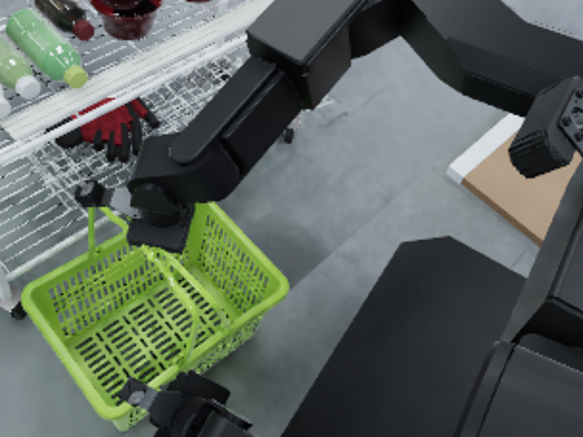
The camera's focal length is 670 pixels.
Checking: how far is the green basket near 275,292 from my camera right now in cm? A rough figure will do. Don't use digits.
One hundred twelve centimetres
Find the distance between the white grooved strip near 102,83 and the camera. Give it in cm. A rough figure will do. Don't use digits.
One hundred two centimetres
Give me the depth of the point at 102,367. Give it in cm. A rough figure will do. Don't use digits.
One hundred sixteen centimetres
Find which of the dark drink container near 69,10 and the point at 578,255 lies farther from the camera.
The dark drink container near 69,10
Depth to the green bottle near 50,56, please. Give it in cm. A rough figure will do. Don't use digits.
Ninety-eight centimetres
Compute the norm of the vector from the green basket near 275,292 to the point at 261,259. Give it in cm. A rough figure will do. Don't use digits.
Six centimetres
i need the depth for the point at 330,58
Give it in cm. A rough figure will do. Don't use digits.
Seventy-two centimetres
